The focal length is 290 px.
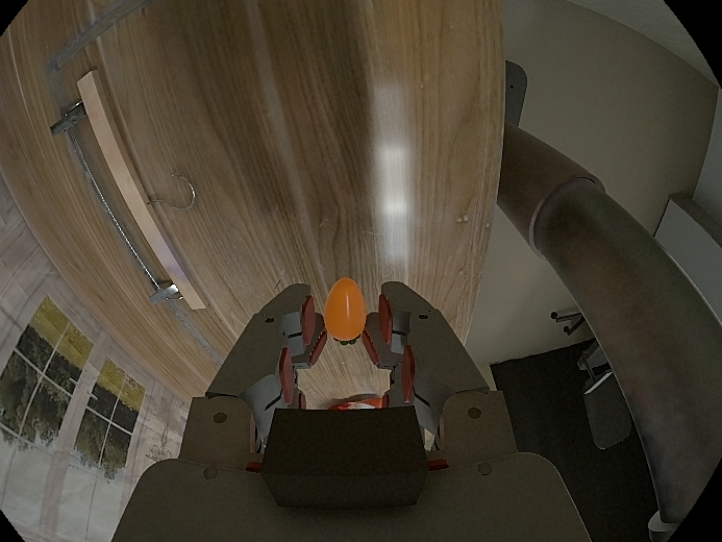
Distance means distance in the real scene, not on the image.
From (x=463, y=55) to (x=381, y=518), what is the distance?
308 mm

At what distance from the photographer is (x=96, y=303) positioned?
0.39 meters

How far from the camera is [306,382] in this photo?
55.7cm

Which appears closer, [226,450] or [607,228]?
[226,450]

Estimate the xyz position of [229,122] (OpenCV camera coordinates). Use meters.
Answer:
(-0.123, -0.142, 0.229)

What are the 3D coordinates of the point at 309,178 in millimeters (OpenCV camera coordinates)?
(-51, -93, 276)

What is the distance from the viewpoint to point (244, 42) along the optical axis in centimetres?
18.0

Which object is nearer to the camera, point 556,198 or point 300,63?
point 300,63

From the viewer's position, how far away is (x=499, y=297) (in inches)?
68.12

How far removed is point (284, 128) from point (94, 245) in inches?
13.82

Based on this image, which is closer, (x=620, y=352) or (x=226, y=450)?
(x=226, y=450)

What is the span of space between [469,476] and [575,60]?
151.7 centimetres

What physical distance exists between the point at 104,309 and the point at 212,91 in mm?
472

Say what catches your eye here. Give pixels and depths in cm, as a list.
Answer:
- wooden hanger (154,228): 28.3 cm
- orange toy carrot (344,306): 21.1 cm

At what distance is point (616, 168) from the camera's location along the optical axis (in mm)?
1104

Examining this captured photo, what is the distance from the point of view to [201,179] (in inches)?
10.42

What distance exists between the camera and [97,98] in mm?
169

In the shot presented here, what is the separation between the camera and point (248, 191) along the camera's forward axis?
0.918 ft
